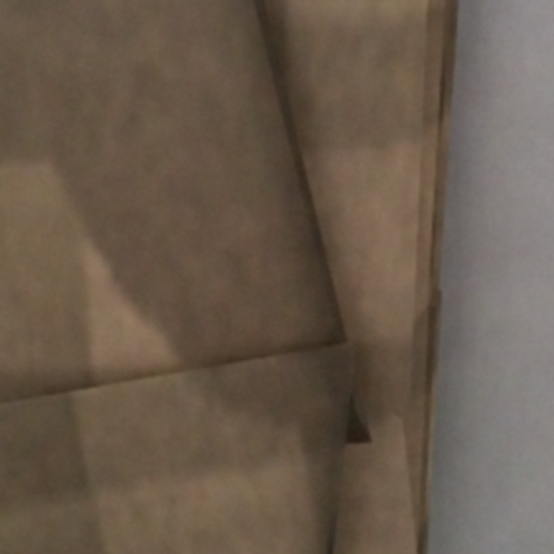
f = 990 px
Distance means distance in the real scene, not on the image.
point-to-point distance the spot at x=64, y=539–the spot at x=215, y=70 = 6.0 centimetres
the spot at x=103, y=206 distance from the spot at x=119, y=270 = 0.8 centimetres
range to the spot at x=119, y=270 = 11.4 centimetres
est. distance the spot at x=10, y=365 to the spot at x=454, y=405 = 7.3 centimetres
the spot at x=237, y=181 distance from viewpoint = 11.2 centimetres
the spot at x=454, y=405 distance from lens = 15.8 centimetres
